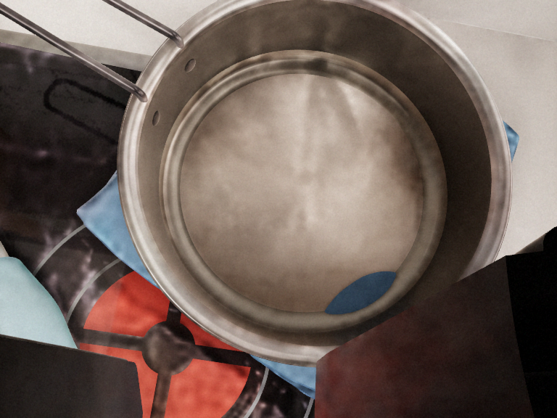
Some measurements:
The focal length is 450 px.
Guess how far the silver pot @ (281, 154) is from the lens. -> about 0.142 metres
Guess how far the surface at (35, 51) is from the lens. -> about 0.148 metres
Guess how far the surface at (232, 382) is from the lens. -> about 0.134 metres
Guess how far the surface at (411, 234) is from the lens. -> about 0.140 metres
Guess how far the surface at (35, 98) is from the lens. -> about 0.145 metres
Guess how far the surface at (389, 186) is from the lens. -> about 0.143 metres
